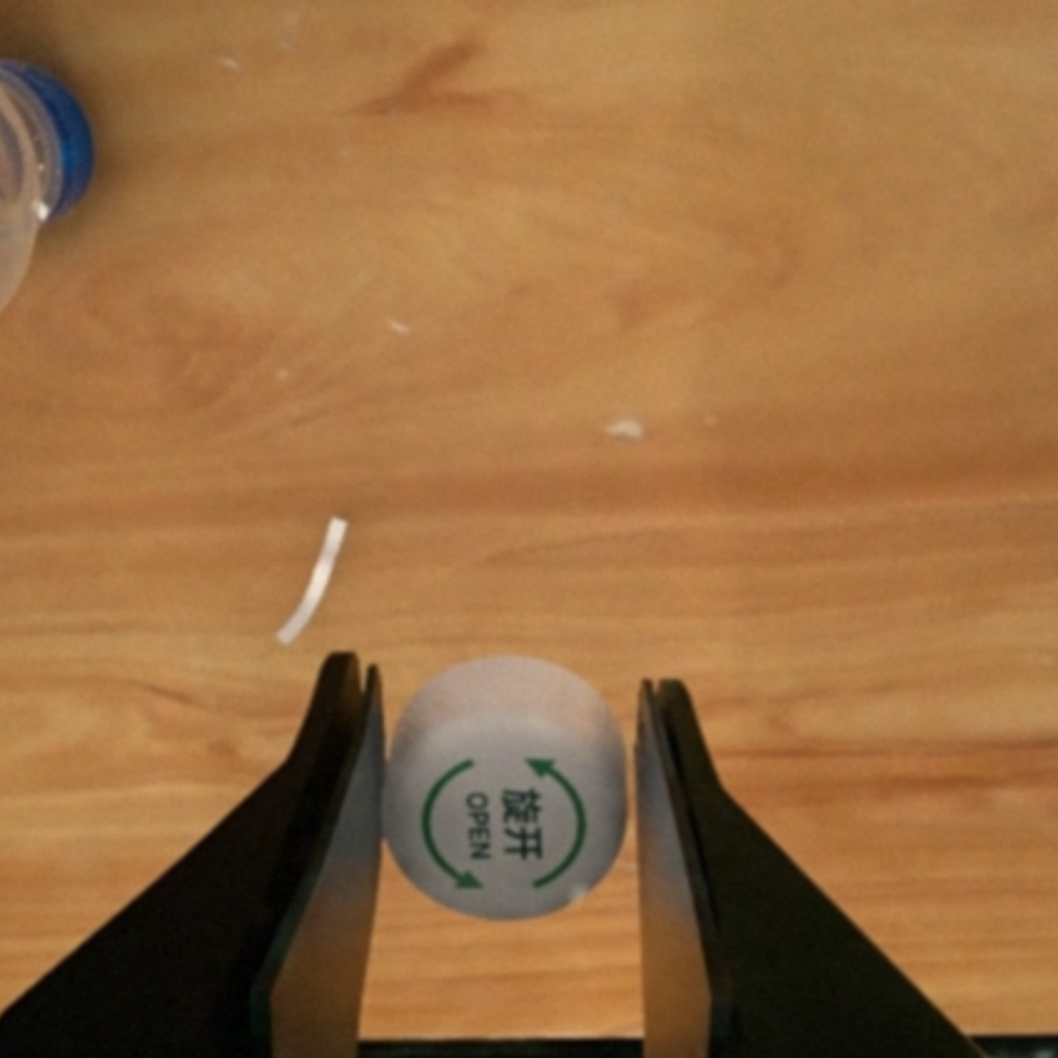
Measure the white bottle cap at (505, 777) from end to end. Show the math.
True size: about 3.2 cm
Opposite edges: (505, 656), (505, 920)
Size in the image = 920 - 656 = 264 px
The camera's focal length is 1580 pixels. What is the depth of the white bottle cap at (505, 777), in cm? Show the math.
Distance = focal length * true size / size in the image = 1580 * 3.2 / 264 = 19.2 cm
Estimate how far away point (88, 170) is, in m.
0.291
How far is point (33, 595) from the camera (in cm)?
33.2
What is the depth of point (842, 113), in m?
0.272
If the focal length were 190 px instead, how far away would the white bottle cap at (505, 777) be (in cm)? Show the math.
Distance = focal length * true size / size in the image = 190 * 3.2 / 264 = 2.3 cm
